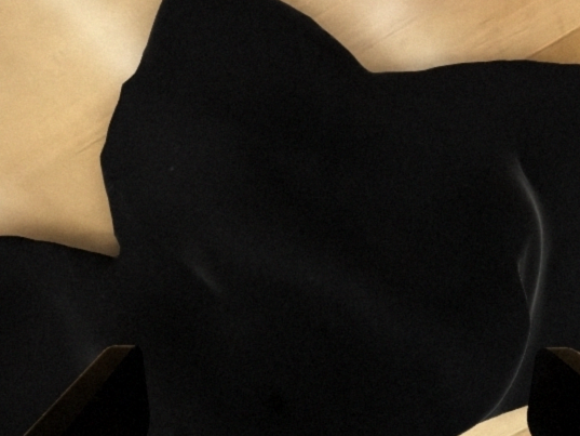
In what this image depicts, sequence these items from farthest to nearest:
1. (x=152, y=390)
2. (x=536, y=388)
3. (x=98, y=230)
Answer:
(x=98, y=230) → (x=152, y=390) → (x=536, y=388)

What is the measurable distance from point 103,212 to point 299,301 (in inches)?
5.52

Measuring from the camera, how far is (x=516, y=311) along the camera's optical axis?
0.442 feet

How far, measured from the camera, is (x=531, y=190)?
0.201 metres

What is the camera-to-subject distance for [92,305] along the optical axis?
0.644 ft

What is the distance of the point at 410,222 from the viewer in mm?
176

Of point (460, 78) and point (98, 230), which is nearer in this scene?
point (460, 78)

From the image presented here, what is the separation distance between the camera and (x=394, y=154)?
0.183m

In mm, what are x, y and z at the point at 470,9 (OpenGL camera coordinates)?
(103, 119, -204)

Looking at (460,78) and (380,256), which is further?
(460,78)

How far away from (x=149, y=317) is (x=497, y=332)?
0.161 meters

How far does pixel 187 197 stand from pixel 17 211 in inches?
5.08

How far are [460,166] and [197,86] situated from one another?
13.6 centimetres

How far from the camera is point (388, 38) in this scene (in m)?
0.206

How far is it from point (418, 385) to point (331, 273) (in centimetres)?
5.4

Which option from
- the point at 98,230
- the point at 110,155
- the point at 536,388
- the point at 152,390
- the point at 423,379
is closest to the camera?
the point at 536,388

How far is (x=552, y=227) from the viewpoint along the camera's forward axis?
0.212m

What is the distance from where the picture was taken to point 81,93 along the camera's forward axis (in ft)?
0.686

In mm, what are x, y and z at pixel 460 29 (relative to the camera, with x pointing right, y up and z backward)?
(99, 109, -206)

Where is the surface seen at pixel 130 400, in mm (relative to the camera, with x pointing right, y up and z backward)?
(-32, -37, -73)

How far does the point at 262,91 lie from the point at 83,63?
0.376 feet

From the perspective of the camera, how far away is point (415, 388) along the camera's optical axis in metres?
0.138

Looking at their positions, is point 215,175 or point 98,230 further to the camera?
point 98,230
